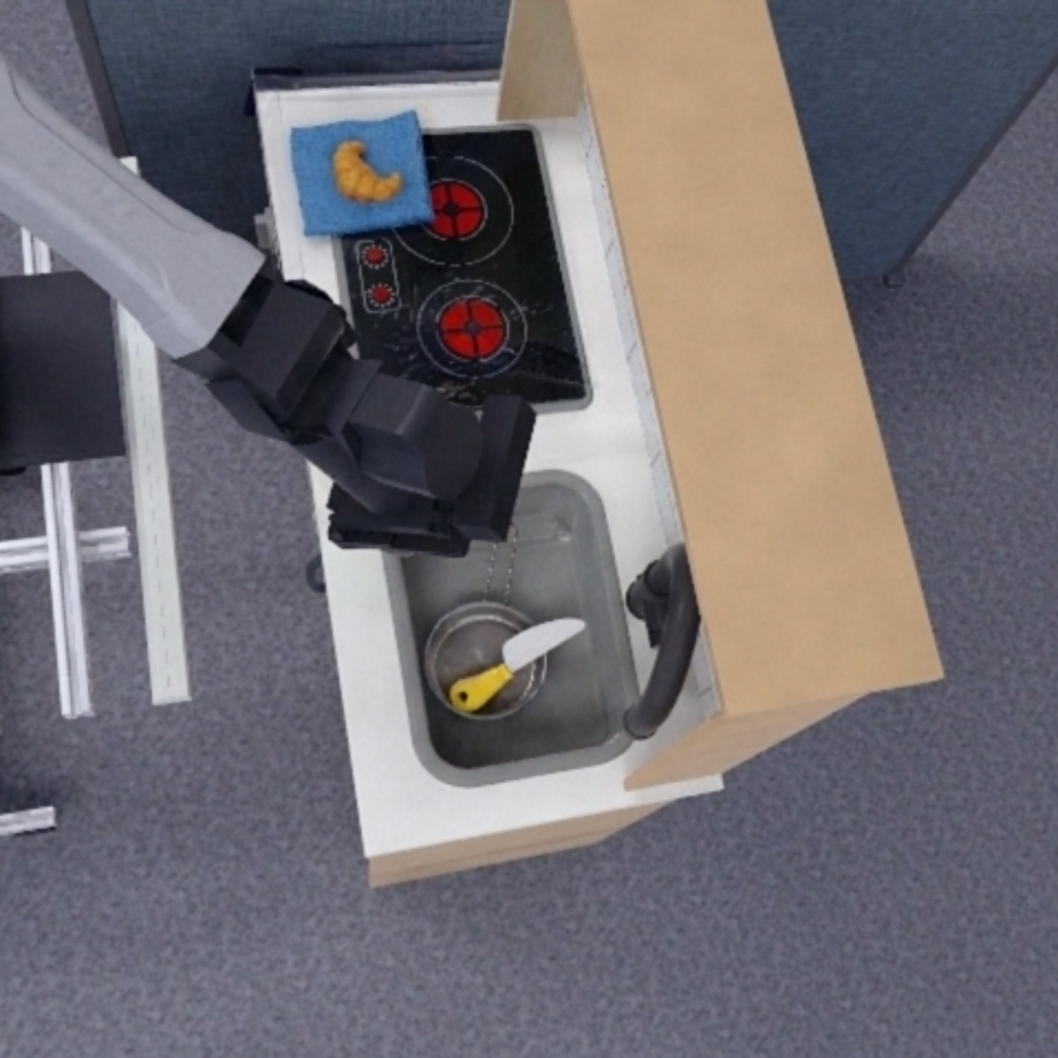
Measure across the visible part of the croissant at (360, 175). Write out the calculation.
Actual span ≈ 5.9 cm
Edge pixels: (335, 155), (389, 199)
Span in pixels = sqrt((389 - 335)^2 + (199 - 155)^2) = 70 px
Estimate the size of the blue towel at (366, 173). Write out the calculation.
Actual span ≈ 11.0 cm
Edge pixels: (295, 183), (425, 165)
Span in pixels = sqrt((425 - 295)^2 + (183 - 165)^2) = 131 px
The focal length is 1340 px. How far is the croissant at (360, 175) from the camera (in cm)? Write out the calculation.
Distance = focal length * actual span / span in pixels = 1340 * 5.9 / 70 = 112.9 cm
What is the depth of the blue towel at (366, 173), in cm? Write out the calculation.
Distance = focal length * actual span / span in pixels = 1340 * 11.0 / 131 = 112.5 cm
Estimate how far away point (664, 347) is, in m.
0.680
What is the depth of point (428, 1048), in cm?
154.6
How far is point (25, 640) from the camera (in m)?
1.593
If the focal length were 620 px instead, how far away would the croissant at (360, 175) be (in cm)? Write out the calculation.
Distance = focal length * actual span / span in pixels = 620 * 5.9 / 70 = 52.3 cm
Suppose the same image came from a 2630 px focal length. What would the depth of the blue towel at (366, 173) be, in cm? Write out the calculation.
Distance = focal length * actual span / span in pixels = 2630 * 11.0 / 131 = 220.8 cm
